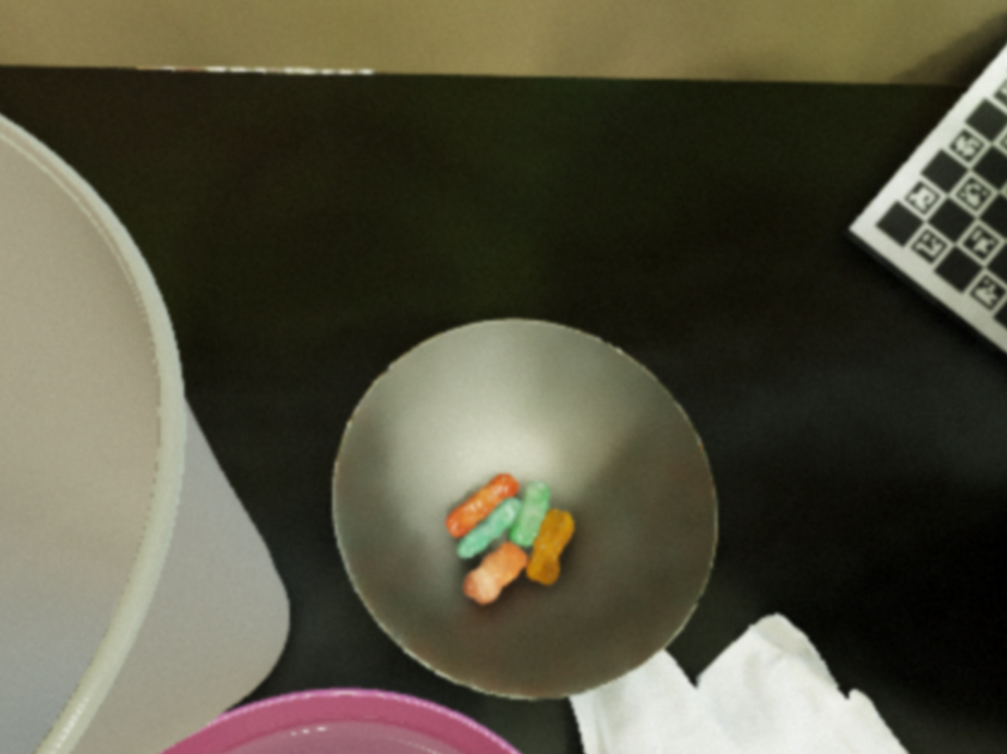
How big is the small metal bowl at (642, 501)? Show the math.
Physical size ≈ 12.7 cm
Edges: (333, 508), (716, 508)
Size in the image = 716 − 333 = 383 px
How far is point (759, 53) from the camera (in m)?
0.344
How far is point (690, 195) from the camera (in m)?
0.316
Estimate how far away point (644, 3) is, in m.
0.302
